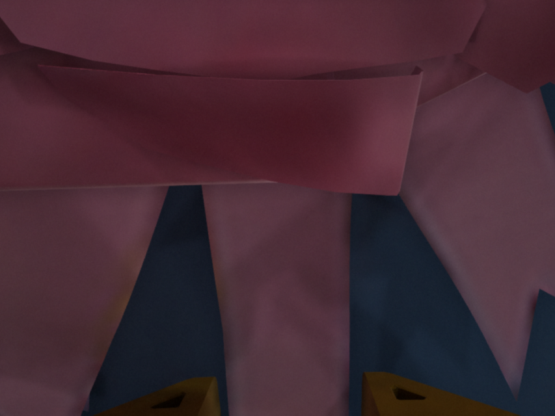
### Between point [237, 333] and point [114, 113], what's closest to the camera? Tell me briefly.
Looks like point [114, 113].

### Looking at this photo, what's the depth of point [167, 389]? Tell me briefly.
It's 0.082 metres away.

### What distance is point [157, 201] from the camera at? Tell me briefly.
Roughly 0.064 metres.

